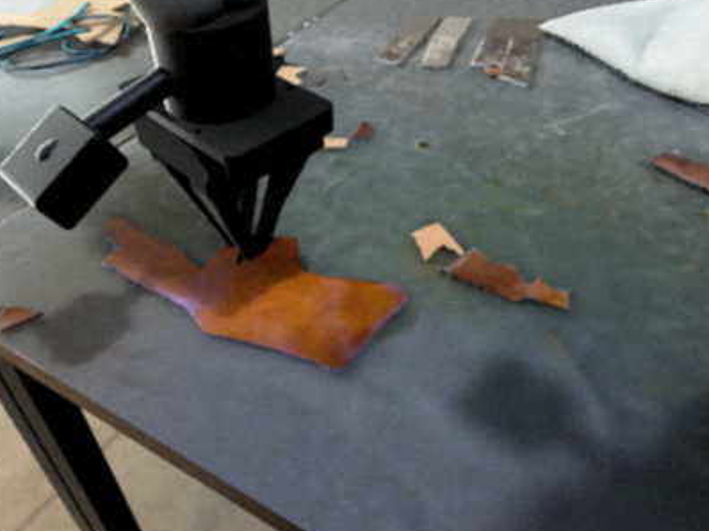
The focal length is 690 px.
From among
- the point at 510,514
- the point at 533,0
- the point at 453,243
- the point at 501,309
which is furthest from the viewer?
the point at 533,0

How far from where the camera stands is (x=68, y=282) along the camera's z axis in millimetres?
419

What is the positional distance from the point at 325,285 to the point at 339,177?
0.117 metres

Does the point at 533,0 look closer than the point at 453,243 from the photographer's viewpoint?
No

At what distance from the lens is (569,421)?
1.096 ft

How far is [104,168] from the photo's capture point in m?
0.293

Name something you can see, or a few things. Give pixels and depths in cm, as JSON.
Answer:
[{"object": "brown offcut", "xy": [6, 319], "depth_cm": 39.0}, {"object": "small brown leather scrap", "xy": [515, 289], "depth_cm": 39.9}, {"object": "large white folded hide", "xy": [695, 59], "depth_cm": 55.0}]

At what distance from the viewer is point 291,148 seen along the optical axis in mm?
350

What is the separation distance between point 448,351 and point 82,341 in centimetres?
20.4

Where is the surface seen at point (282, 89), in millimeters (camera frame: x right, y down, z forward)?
(-37, -88, 348)

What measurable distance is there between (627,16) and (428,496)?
491 mm

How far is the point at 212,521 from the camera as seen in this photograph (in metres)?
1.198

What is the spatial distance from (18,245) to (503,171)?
33.5cm

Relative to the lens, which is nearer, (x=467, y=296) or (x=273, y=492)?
(x=273, y=492)

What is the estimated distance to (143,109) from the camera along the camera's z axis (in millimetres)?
310

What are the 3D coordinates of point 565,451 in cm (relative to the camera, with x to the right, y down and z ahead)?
(9.8, 8.7, 32.1)

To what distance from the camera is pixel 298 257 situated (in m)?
0.425

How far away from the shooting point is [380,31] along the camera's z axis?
2.227ft
